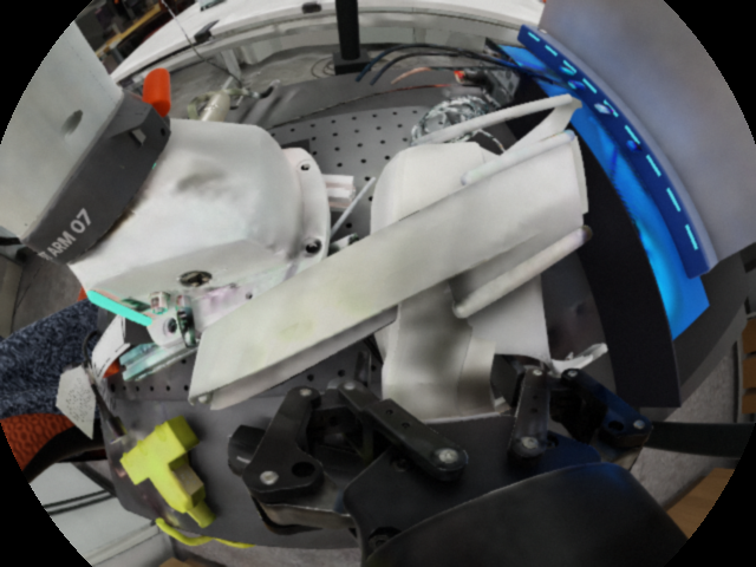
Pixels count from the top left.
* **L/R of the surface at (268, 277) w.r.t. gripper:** Left.
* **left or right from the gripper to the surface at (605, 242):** Right.
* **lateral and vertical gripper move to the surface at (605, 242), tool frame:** 18.8cm to the right, 7.9cm up.
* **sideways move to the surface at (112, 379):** 33.6cm to the left.
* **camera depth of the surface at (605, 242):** 20.4cm.
